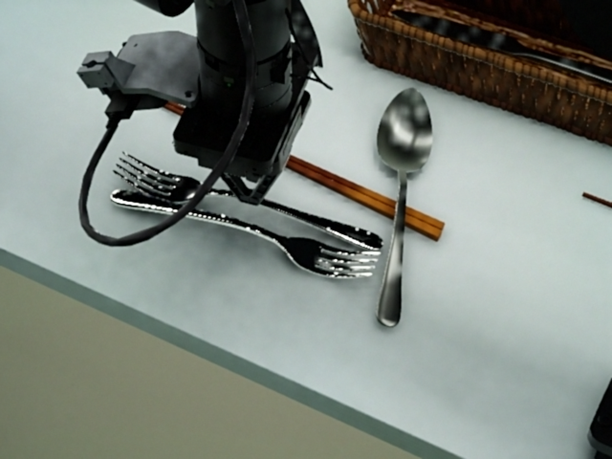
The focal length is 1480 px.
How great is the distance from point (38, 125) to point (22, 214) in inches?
3.20

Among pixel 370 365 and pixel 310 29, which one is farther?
pixel 310 29

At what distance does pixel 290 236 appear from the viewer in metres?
1.018

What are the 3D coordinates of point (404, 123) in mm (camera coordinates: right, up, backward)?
(72, 77, -1069)

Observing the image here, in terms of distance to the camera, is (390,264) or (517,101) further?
(517,101)

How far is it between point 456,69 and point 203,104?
235 millimetres

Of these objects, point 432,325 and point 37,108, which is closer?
point 432,325

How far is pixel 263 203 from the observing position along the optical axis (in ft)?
3.333

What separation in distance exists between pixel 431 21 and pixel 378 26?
69mm

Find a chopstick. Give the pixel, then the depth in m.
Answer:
(358, 188), 1.036 m

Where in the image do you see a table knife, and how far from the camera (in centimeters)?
(453, 27), 112.9 centimeters

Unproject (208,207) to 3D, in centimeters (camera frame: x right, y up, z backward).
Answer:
(-6.8, 1.5, -103.2)

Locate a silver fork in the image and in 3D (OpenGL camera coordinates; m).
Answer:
(188, 184), at (-0.083, 0.032, -1.039)

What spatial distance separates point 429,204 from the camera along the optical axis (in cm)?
103.7

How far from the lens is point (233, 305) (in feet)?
3.228

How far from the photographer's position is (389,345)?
0.967 m

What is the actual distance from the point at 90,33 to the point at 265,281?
0.877ft

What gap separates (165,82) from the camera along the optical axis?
0.924 m

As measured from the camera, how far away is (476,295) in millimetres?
991

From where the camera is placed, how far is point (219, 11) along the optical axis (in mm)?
839

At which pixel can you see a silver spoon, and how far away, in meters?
[404,120], 1.069 meters
